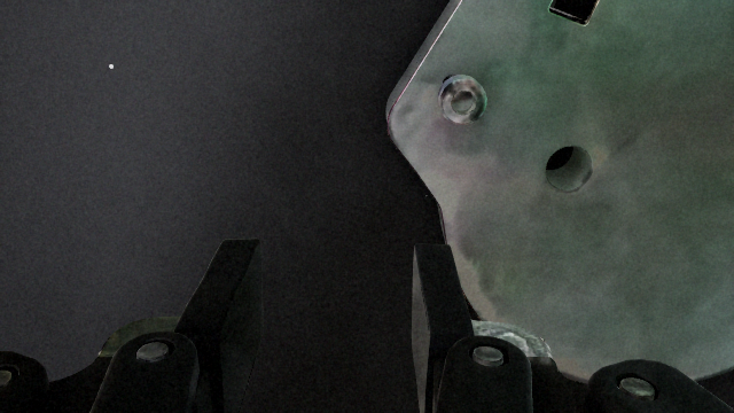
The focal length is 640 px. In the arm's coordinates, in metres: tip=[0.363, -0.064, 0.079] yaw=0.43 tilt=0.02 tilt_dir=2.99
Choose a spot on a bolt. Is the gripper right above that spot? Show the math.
Bolt: pixel (465, 98)
Spot straight below the gripper: (352, 153)
Offset right in the picture ~ 0.034 m
Offset up in the picture ~ 0.028 m
Picture right, in the arm's axes = (cos(yaw), sin(yaw)) = (cos(0.43), sin(0.43)) = (0.909, 0.417)
Picture up, in the arm's axes = (-sin(yaw), cos(yaw)) = (-0.417, 0.909)
Move = offset right * picture right + offset up * picture up = 0.034 * (0.909, 0.417) + 0.028 * (-0.417, 0.909) = (0.019, 0.040) m
Target = tip + move = (0.363, -0.064) + (0.019, 0.040) = (0.382, -0.024) m
Distance to move = sqrt(0.019**2 + 0.040**2) = 0.044 m
Lined up (within 0.02 m)? 0.044 >= 0.02, so no
